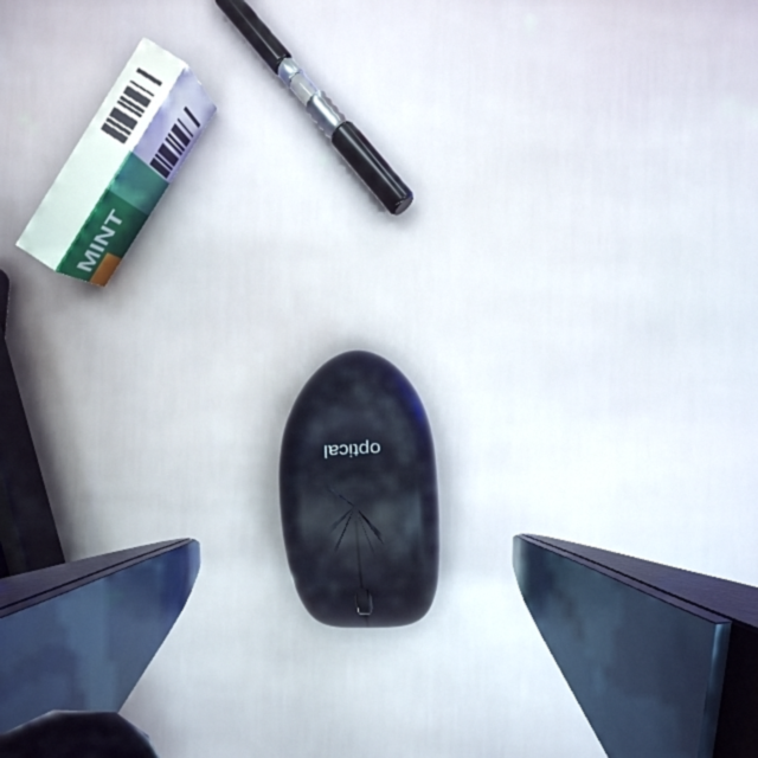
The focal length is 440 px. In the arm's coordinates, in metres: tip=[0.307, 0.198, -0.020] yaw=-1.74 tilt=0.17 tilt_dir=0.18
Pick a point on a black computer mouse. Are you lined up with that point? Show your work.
Black computer mouse: pixel (385, 476)
Spot straight below the gripper: (365, 519)
Gap right in the image ~ 0.007 m
Gap up in the image ~ 0.015 m
Image right, in the arm's axes = (cos(yaw), sin(yaw)) = (cos(-1.74), sin(-1.74)) = (-0.168, -0.986)
Image up, in the arm's axes = (-sin(yaw), cos(yaw)) = (0.986, -0.168)
Move = gap right * image right + gap up * image up = 0.007 * (-0.168, -0.986) + 0.015 * (0.986, -0.168) = (0.014, -0.009) m
New position = tip + move = (0.307, 0.198) + (0.014, -0.009) = (0.321, 0.189) m
Length of the move = sqrt(0.014**2 + (-0.009)**2) = 0.017 m
Lined up (within 0.02 m)? 0.017 < 0.02, so yes
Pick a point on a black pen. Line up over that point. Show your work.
Black pen: pixel (288, 69)
Spot straight below the gripper: (365, 519)
Gap right in the image ~ -0.034 m
Gap up in the image ~ 0.174 m
Image right, in the arm's axes = (cos(yaw), sin(yaw)) = (cos(-1.74), sin(-1.74)) = (-0.168, -0.986)
Image up, in the arm's axes = (-sin(yaw), cos(yaw)) = (0.986, -0.168)
Move = gap right * image right + gap up * image up = -0.034 * (-0.168, -0.986) + 0.174 * (0.986, -0.168) = (0.177, 0.004) m
New position = tip + move = (0.307, 0.198) + (0.177, 0.004) = (0.484, 0.202) m
Length of the move = sqrt(0.177**2 + 0.004**2) = 0.177 m
Lined up before moving (within 0.02 m)? 0.177 >= 0.02, so no
